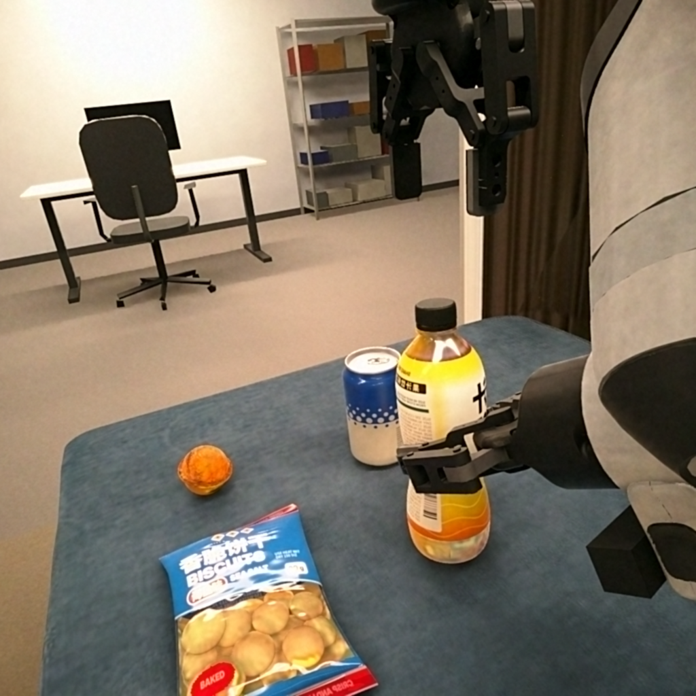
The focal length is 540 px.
What depth does the camera see point (516, 104) at?
281 mm from the camera.

Depth to point (414, 406), please.
378 mm.

Tell me the distance from the viewpoint to point (614, 478).
261 mm from the camera.

Guess how far point (401, 456) is from the lens.
Roughly 388 mm.

Compute the norm of the vector from point (401, 456) to point (614, 478).
Just about 157 mm.

what is distance of point (654, 315) to the camera
Its depth is about 145 mm.

